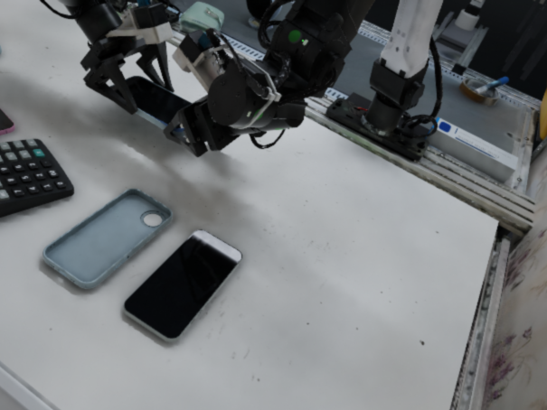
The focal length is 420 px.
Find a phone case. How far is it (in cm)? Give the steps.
Pixel: (72, 258)
Edge pixels: (60, 273), (160, 202)
Size in the image = √((160 − 60)² + (273 − 202)²) = 123 px
Real size ≈ 15.4 cm
Depth = focal length × real size ÷ size in the image = 420 × 15.4 ÷ 123 = 52.6 cm
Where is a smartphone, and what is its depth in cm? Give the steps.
Pixel: (182, 297)
Edge pixels: (160, 265), (208, 303)
Size in the image = √((208 − 160)² + (303 − 265)²) = 61 px
Real size ≈ 7.3 cm
Depth = focal length × real size ÷ size in the image = 420 × 7.3 ÷ 61 = 50.3 cm
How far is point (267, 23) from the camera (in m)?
0.53
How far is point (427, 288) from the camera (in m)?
0.57
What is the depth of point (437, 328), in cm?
53.3
